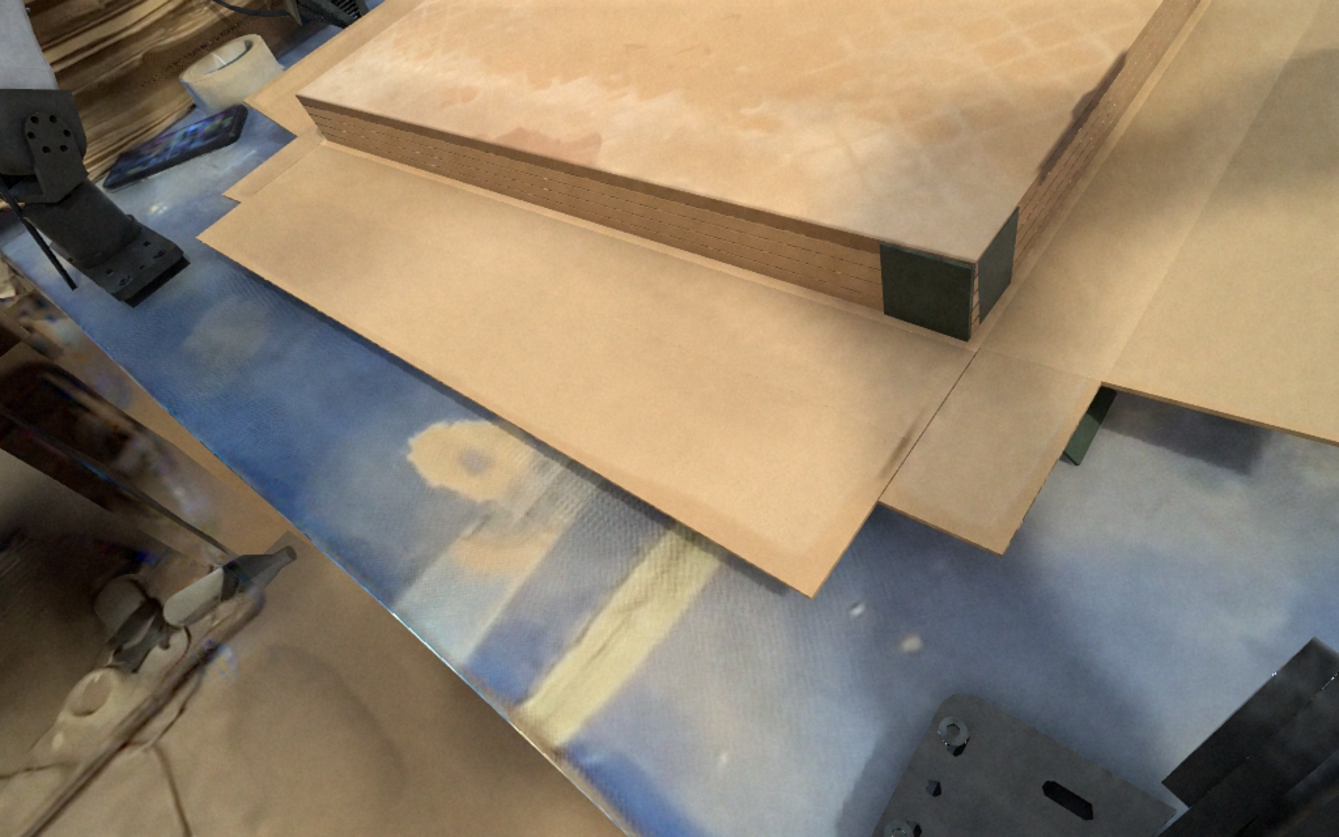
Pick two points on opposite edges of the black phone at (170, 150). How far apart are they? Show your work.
Real span ≈ 17.8 cm
Edges: (104, 179), (245, 119)
Apparent span = √((245 − 104)² + (179 − 119)²) = 153 px
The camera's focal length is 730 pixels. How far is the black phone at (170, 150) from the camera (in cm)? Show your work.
Distance from the camera = focal length × real span ÷ apparent span = 730 × 17.8 ÷ 153 = 84.9 cm
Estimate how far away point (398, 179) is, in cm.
59.1
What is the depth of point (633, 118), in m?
0.45
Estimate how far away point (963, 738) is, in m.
0.25
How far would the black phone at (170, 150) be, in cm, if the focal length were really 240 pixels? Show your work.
Distance from the camera = focal length × real span ÷ apparent span = 240 × 17.8 ÷ 153 = 27.9 cm
